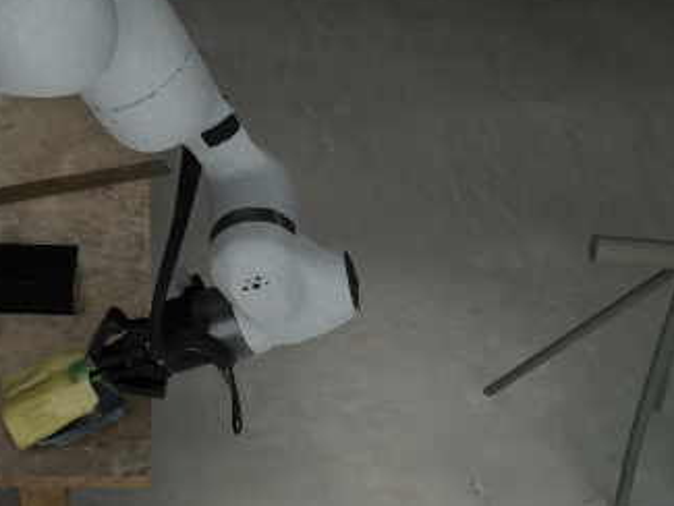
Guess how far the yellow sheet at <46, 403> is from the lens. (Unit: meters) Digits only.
1.26
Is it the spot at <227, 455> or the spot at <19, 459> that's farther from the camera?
spot at <227, 455>
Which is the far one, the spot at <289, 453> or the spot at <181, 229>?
spot at <289, 453>
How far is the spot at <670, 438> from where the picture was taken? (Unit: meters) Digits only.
2.60
